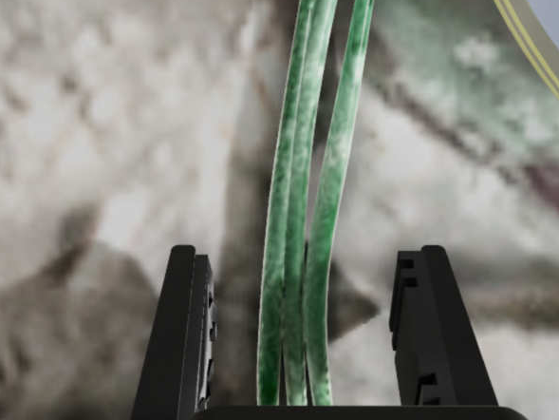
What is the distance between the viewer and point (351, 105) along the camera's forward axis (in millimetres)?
130

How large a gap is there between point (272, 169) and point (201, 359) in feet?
0.13

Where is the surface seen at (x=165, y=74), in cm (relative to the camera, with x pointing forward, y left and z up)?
(13.7, 1.9, 2.3)

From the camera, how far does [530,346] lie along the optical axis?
14.3 cm

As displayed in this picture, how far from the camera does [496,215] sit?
14.1 cm

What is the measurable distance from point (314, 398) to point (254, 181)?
38 mm

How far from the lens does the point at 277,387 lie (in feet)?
0.46

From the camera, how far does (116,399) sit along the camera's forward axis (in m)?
0.14

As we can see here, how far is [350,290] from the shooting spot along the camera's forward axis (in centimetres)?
14.4

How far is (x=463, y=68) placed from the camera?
5.36 inches

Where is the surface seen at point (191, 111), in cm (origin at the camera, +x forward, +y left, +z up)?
(13.8, 1.5, 1.6)

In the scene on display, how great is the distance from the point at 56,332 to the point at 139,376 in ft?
0.05

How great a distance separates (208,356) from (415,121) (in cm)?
5.2

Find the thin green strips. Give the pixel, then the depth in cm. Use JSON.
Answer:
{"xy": [294, 302], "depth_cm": 13.6}

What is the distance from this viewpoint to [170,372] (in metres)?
0.11
